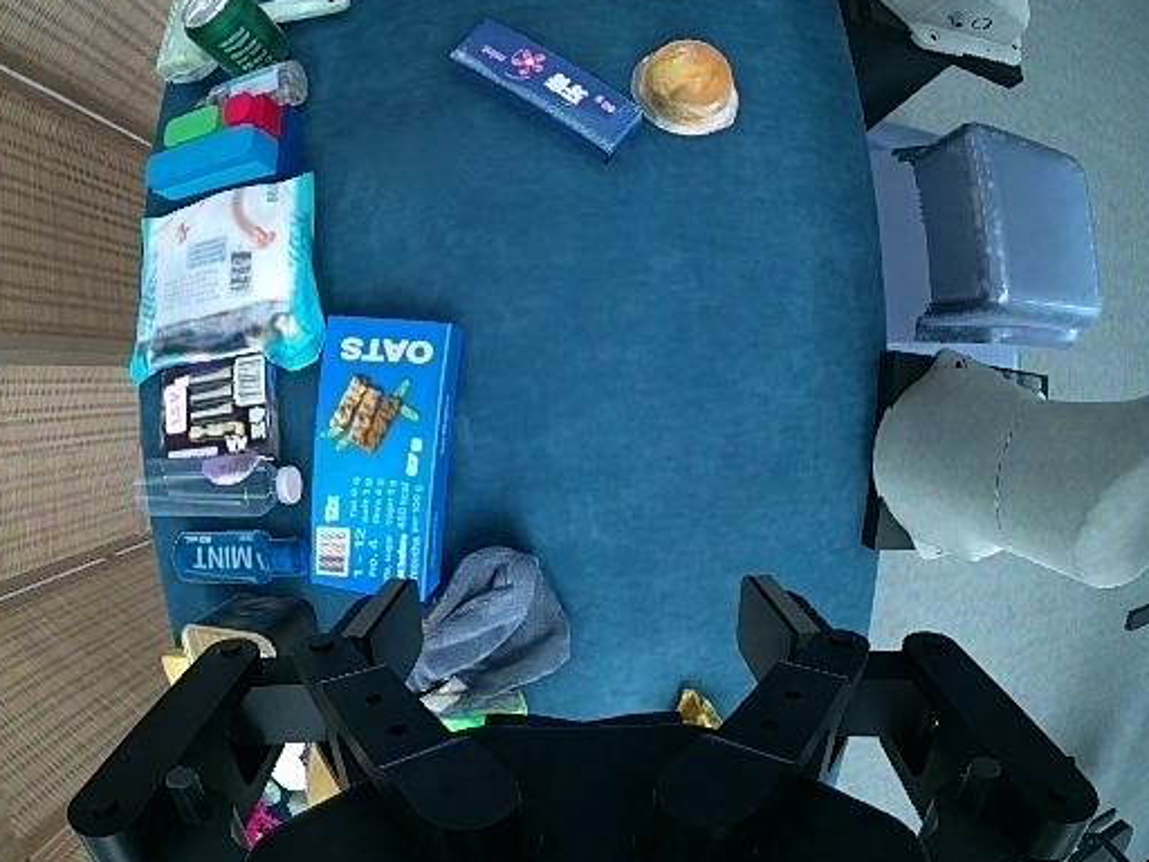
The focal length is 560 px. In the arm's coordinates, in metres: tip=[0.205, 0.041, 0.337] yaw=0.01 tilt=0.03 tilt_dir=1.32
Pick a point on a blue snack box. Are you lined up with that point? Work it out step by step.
Blue snack box: at (389, 519)
Where the gripper would land: (573, 458)
Error right in the image ≈ -0.139 m
Error up in the image ≈ -0.042 m
Image right, in the arm's axes = (cos(yaw), sin(yaw)) = (cos(0.01), sin(0.01)) = (1.000, 0.010)
Image up, in the arm's axes = (-sin(yaw), cos(yaw)) = (-0.010, 1.000)
Move = error right * image right + error up * image up = -0.139 * (1.000, 0.010) + (-0.042) * (-0.010, 1.000) = (-0.139, -0.043) m
Target = tip + move = (0.205, 0.041) + (-0.139, -0.043) = (0.066, -0.002) m
Length of the move = sqrt((-0.139)^2 + (-0.043)^2) = 0.145 m
Lined up (within 0.02 m)? 0.145 >= 0.02, so no
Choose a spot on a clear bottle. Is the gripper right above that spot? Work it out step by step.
Clear bottle: at (180, 494)
Where the gripper would land: (573, 458)
Error right in the image ≈ -0.329 m
Error up in the image ≈ -0.026 m
Image right, in the arm's axes = (cos(yaw), sin(yaw)) = (cos(0.01), sin(0.01)) = (1.000, 0.010)
Image up, in the arm's axes = (-sin(yaw), cos(yaw)) = (-0.010, 1.000)
Move = error right * image right + error up * image up = -0.329 * (1.000, 0.010) + (-0.026) * (-0.010, 1.000) = (-0.329, -0.029) m
Target = tip + move = (0.205, 0.041) + (-0.329, -0.029) = (-0.124, 0.012) m
Length of the move = sqrt((-0.329)^2 + (-0.029)^2) = 0.330 m
Lined up (within 0.02 m)? 0.330 >= 0.02, so no
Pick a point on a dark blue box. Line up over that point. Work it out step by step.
Dark blue box: at (490, 43)
Where the gripper would land: (573, 458)
Error right in the image ≈ -0.069 m
Error up in the image ≈ 0.345 m
Image right, in the arm's axes = (cos(yaw), sin(yaw)) = (cos(0.01), sin(0.01)) = (1.000, 0.010)
Image up, in the arm's axes = (-sin(yaw), cos(yaw)) = (-0.010, 1.000)
Move = error right * image right + error up * image up = -0.069 * (1.000, 0.010) + 0.345 * (-0.010, 1.000) = (-0.072, 0.344) m
Target = tip + move = (0.205, 0.041) + (-0.072, 0.344) = (0.133, 0.385) m
Length of the move = sqrt((-0.072)^2 + 0.344^2) = 0.351 m
Already lined up (within 0.02 m)? 0.351 >= 0.02, so no
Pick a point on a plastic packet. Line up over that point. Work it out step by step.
Plastic packet: at (223, 279)
Where the gripper would land: (573, 458)
Error right in the image ≈ -0.274 m
Error up in the image ≈ 0.147 m
Image right, in the arm's axes = (cos(yaw), sin(yaw)) = (cos(0.01), sin(0.01)) = (1.000, 0.010)
Image up, in the arm's axes = (-sin(yaw), cos(yaw)) = (-0.010, 1.000)
Move = error right * image right + error up * image up = -0.274 * (1.000, 0.010) + 0.147 * (-0.010, 1.000) = (-0.275, 0.144) m
Target = tip + move = (0.205, 0.041) + (-0.275, 0.144) = (-0.070, 0.185) m
Length of the move = sqrt((-0.275)^2 + 0.144^2) = 0.310 m
Already lined up (within 0.02 m)? 0.310 >= 0.02, so no
